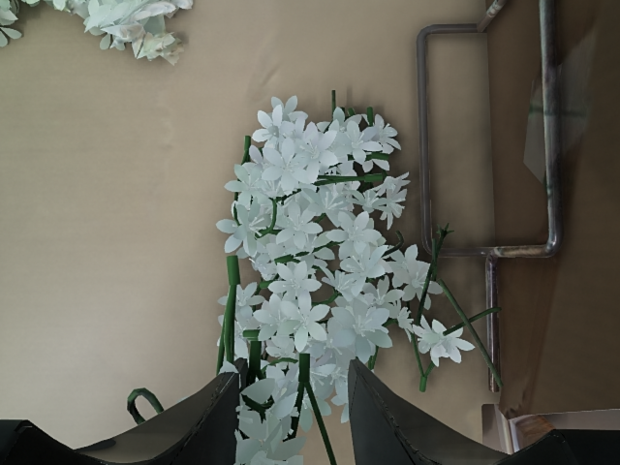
Q: How far am I from the white flower sprigs @ (442, 343), measured at the fingertips in cm?
A: 12.5 centimetres
